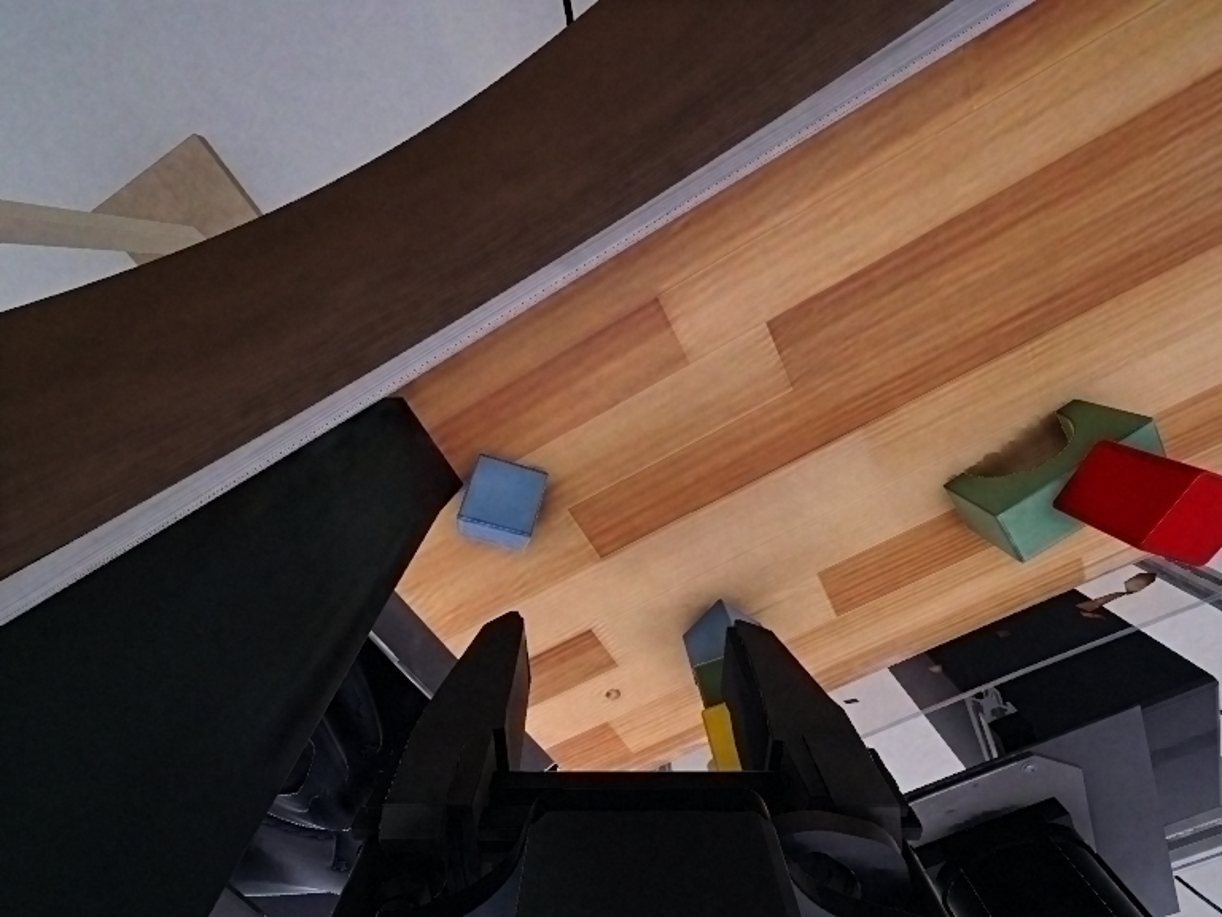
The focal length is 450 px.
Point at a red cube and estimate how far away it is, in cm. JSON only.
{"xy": [1138, 487], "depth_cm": 14.8}
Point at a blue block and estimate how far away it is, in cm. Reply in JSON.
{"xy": [495, 510], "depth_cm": 17.4}
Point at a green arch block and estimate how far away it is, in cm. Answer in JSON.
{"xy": [988, 513], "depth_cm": 17.6}
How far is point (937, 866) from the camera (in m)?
0.268
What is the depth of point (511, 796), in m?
0.085
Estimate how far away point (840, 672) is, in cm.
23.9
